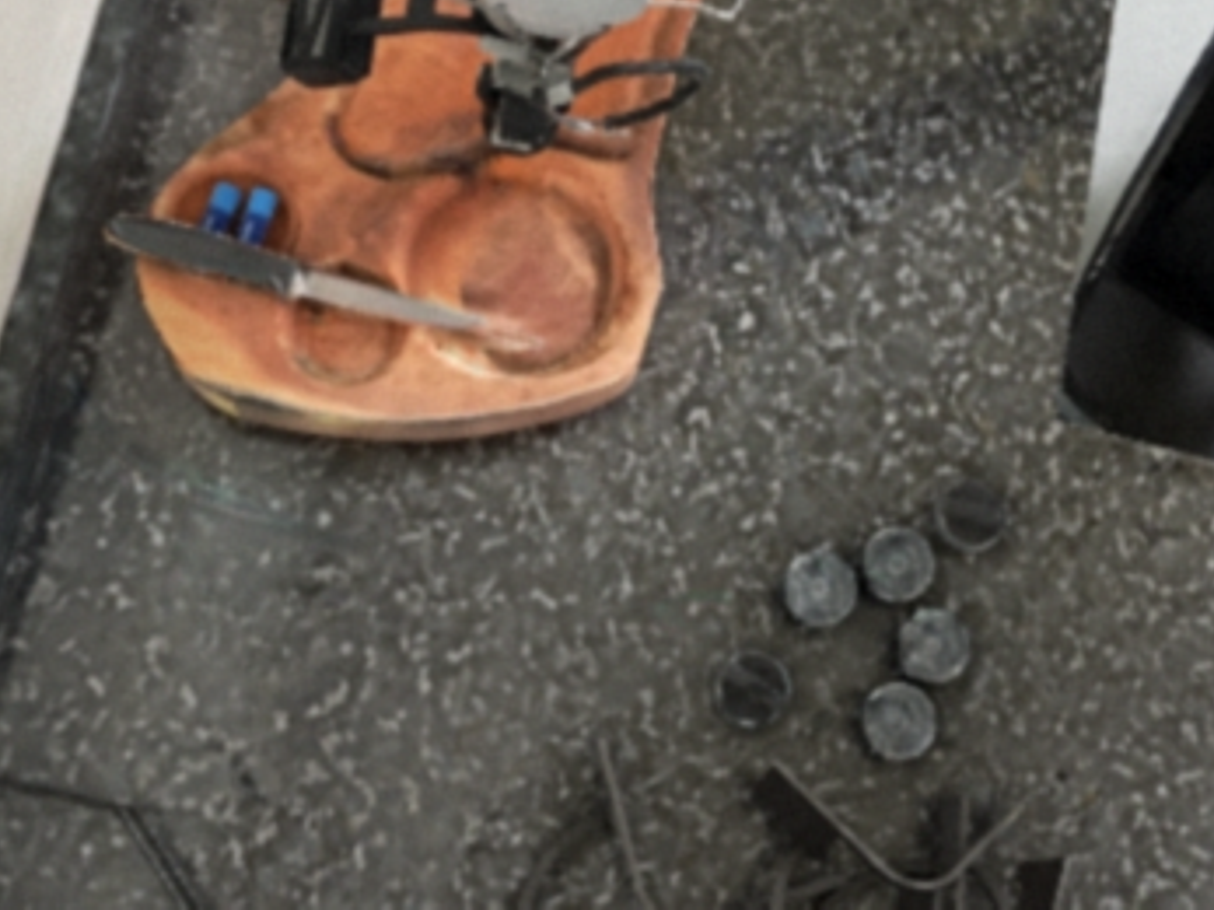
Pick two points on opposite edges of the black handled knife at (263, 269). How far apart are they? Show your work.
Real span ≈ 19.5 cm
Endpoints: (105, 220), (455, 328)
Apparent span = √((455 − 105)² + (328 − 220)²) = 366 px
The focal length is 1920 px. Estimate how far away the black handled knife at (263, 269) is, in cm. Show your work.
Distance = focal length × real span / apparent span = 1920 × 19.5 / 366 = 102.3 cm
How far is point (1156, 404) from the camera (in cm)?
190.1
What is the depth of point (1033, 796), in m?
1.108
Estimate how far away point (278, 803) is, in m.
1.029
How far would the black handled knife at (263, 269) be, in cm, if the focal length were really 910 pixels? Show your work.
Distance = focal length × real span / apparent span = 910 × 19.5 / 366 = 48.5 cm
